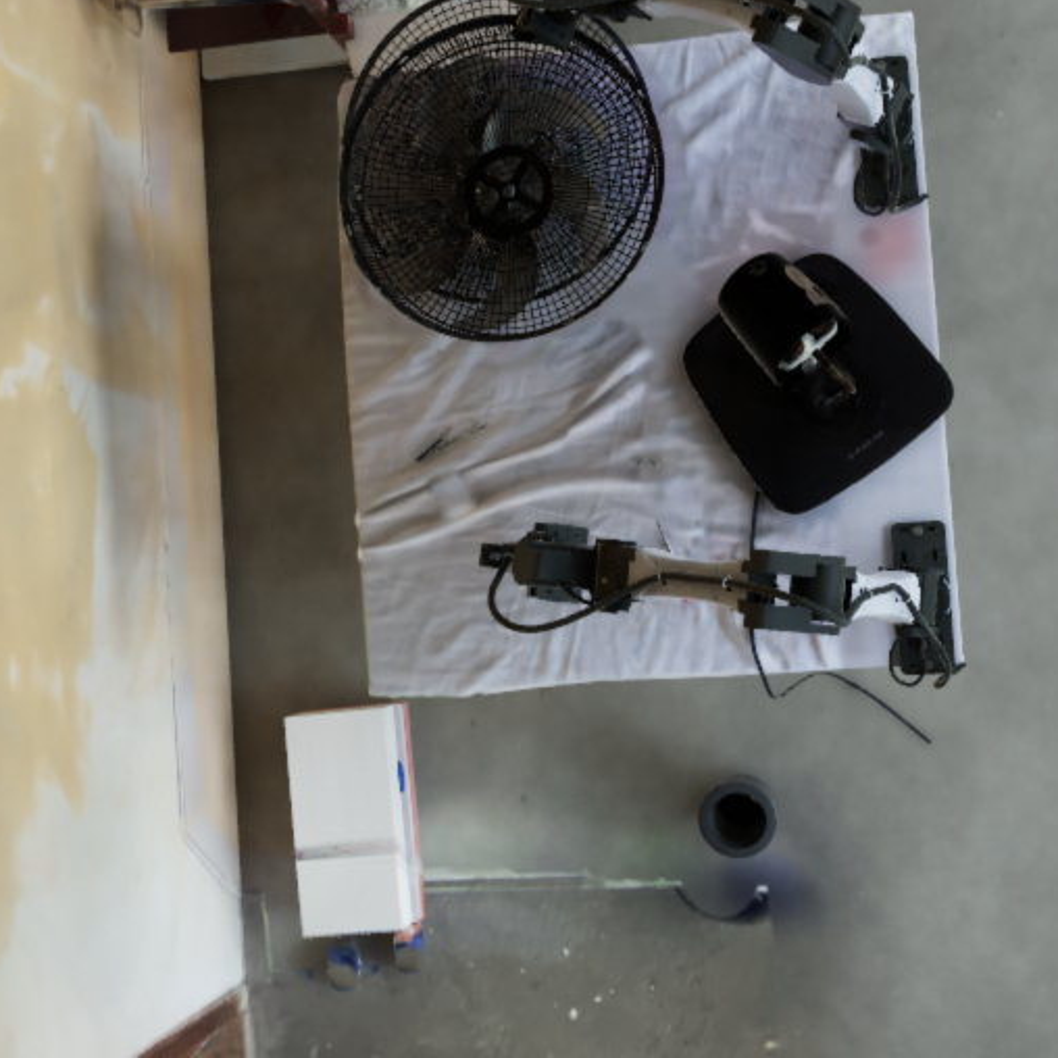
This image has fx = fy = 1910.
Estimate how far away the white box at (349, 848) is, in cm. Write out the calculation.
True size ≈ 38.5 cm
Endpoints: (338, 710), (357, 934)
Size in the image = √((357 − 338)² + (934 − 710)²) = 225 px
Distance = focal length × true size ÷ size in the image = 1910 × 38.5 ÷ 225 = 326.8 cm
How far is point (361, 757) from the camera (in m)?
3.30
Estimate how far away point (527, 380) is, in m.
2.64
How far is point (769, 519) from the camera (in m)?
2.56
